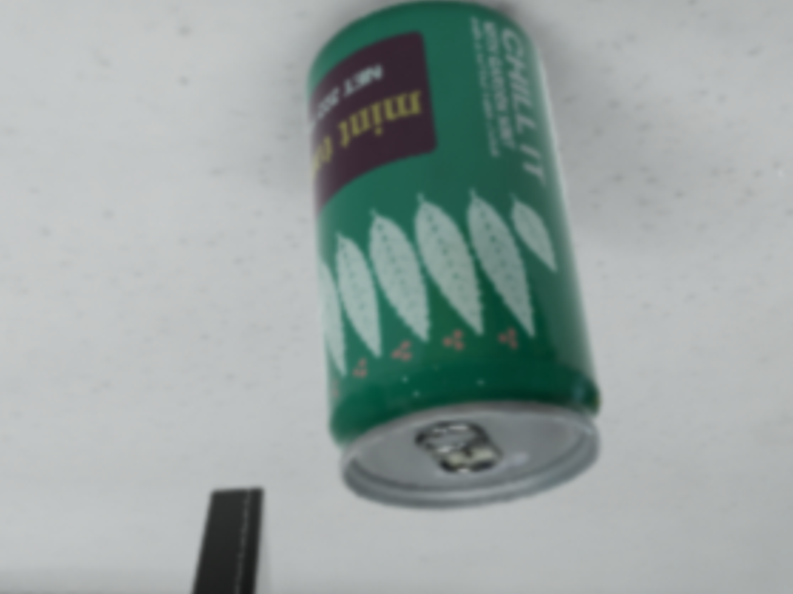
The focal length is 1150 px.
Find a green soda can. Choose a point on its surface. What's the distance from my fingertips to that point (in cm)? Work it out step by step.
Where the fingertips would meet: pixel (553, 496), depth ≈ 17.4 cm
Green soda can: pixel (407, 197), depth ≈ 23.2 cm
Forward = object depth − fingertip depth = 23.2 − 17.4 = 5.8 cm
Right of the fingertips ≈ -1.9 cm
Down from the fingertips ≈ -5.6 cm
Straight-line distance = √(forward² + right² + down²) = √(5.8² + (-1.9)² + (-5.6)²) = 8.3 cm
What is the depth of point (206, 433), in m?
0.47
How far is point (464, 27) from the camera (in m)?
0.25
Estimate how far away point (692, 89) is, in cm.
29.5
